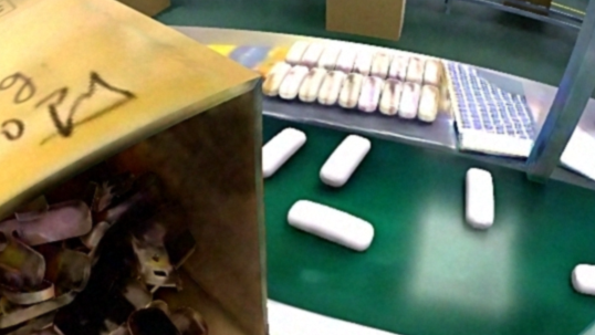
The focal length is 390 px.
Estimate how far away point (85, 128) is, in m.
0.119
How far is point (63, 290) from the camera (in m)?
0.294
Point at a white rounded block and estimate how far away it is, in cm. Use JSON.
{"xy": [340, 233], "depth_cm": 41.0}
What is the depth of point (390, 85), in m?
0.620
